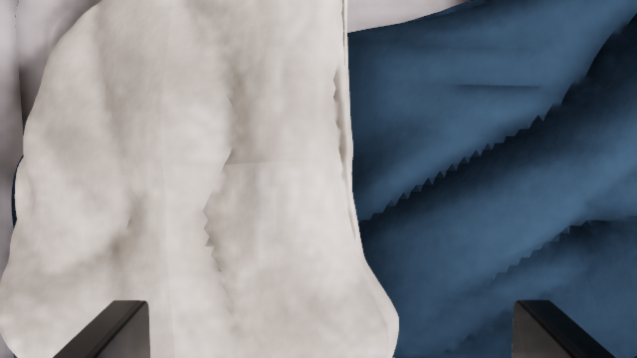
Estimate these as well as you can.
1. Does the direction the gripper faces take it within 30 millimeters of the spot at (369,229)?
Yes.
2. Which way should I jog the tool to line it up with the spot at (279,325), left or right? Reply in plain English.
Left!
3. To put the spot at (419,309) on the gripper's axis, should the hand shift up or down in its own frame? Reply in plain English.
It's down in the gripper's frame.
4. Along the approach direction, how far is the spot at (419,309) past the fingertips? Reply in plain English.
About 59 millimeters along the axis.
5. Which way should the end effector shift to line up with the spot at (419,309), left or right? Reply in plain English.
Right, I think.
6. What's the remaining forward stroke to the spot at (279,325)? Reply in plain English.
It's 23 millimeters.
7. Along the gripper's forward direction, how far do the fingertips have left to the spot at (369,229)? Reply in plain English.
62 millimeters or so.
